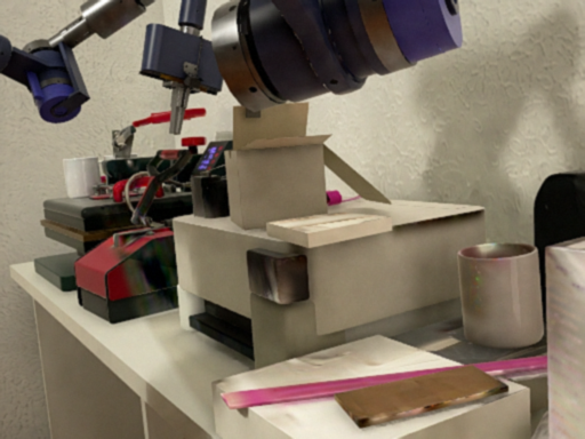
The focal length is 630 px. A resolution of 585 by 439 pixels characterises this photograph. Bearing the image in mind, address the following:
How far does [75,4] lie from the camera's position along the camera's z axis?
69.61 inches

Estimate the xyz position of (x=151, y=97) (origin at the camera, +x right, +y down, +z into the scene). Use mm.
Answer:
(-427, -368, 1905)

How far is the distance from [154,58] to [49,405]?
1075mm

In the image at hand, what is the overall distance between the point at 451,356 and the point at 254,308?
227 millimetres

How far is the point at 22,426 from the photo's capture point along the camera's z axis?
1.775 m

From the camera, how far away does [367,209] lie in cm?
90.0

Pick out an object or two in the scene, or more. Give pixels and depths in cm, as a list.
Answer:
- pale pink mug (496,301): 64.2 cm
- open cardboard box (280,177): 78.3 cm
- flat brown rectangle (369,400): 52.7 cm

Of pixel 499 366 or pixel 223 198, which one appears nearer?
pixel 499 366

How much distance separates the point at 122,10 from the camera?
1.133m

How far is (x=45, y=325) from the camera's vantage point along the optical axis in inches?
66.46

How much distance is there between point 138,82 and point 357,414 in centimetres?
157.1

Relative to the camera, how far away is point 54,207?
1.452 meters

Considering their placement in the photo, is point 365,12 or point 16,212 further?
point 16,212

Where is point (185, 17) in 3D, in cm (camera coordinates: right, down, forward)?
(-19.4, -36.6, 114.2)

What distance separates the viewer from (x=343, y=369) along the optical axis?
24.51 inches

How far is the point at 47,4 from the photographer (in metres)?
1.728

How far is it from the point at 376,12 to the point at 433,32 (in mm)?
34

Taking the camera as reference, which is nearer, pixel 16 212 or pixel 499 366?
pixel 499 366
